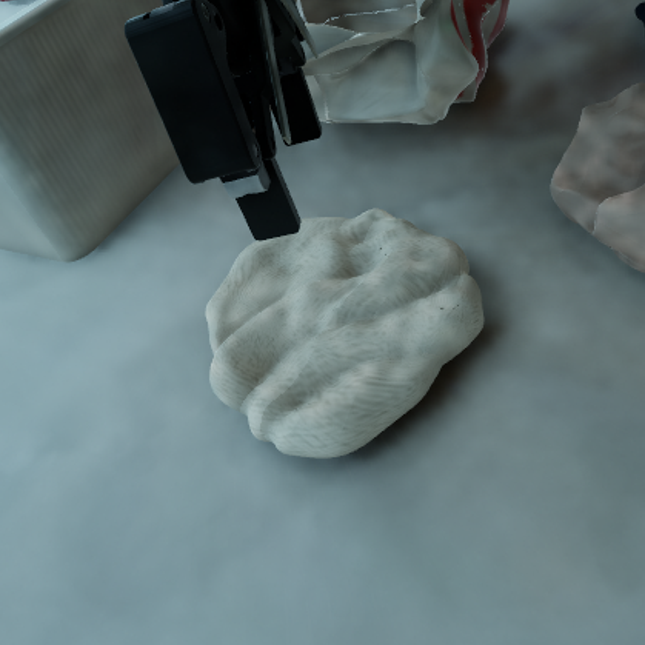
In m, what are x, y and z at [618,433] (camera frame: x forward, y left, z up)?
(0.273, -0.129, -0.048)

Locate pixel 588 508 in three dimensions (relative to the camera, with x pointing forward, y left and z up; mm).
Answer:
(254, -108, -76)

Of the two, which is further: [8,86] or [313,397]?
[8,86]

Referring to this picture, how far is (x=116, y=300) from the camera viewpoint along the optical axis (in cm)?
43.8

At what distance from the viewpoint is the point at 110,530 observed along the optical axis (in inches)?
12.02

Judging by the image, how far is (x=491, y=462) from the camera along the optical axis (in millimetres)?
278

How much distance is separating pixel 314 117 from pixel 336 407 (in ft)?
0.512

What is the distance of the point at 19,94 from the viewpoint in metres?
0.421

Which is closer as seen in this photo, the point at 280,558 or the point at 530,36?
the point at 280,558

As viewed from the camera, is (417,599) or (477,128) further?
(477,128)

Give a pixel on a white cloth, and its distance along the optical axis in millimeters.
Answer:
(333, 376), 309 millimeters

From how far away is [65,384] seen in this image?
0.390m

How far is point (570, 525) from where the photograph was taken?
25.1 centimetres

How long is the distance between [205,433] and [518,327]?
178 mm

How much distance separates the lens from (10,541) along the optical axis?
0.317m

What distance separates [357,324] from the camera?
31.9 cm

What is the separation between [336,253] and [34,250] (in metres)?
0.291

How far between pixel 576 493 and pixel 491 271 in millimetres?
142
